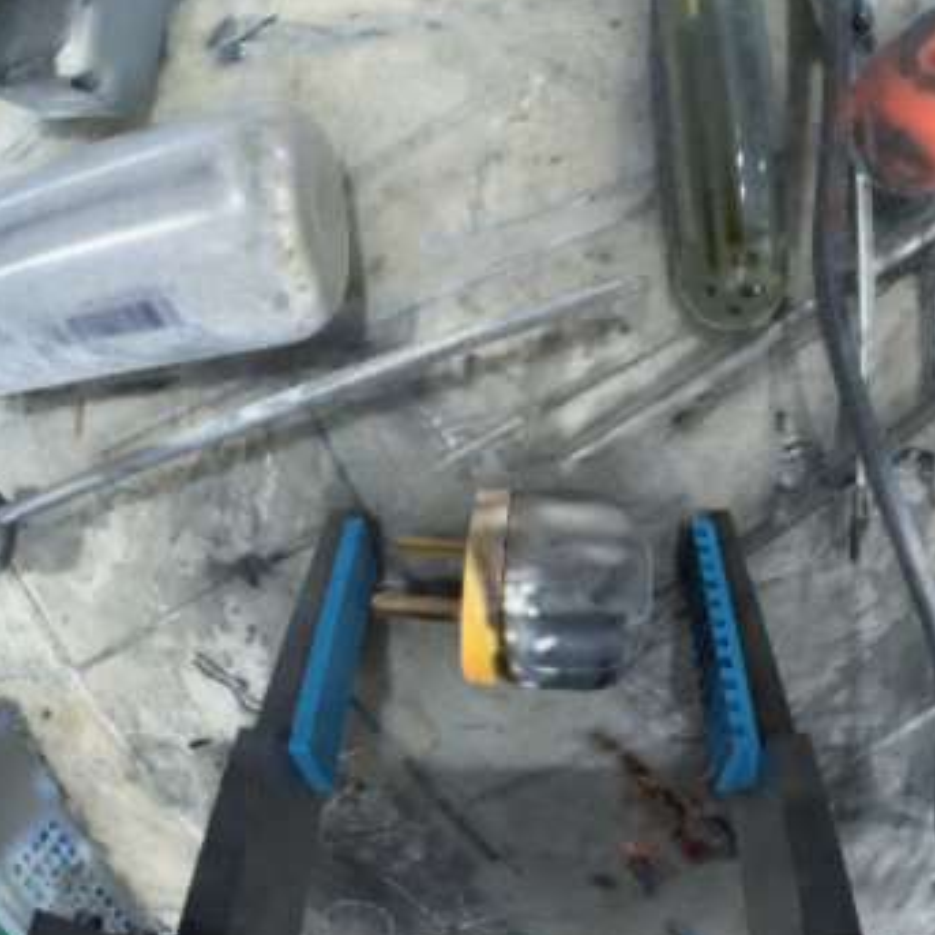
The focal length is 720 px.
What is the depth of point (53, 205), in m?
0.093
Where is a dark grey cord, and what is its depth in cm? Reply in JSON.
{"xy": [917, 560], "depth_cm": 11.1}
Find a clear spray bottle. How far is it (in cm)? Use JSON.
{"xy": [273, 246], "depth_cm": 9.7}
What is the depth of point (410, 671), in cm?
15.0
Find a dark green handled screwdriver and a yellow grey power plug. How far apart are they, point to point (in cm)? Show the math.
Dark green handled screwdriver: pixel (707, 134), depth ≈ 11.4 cm
Yellow grey power plug: pixel (562, 628), depth ≈ 11.1 cm
Gap across the image ≈ 8.5 cm
Depth gap = 11.4 - 11.1 = 0.3 cm
Total distance = sqrt(gap across the image^2 + depth gap^2) = sqrt(8.5^2 + 0.3^2) = 8.5 cm
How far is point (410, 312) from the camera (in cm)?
13.8
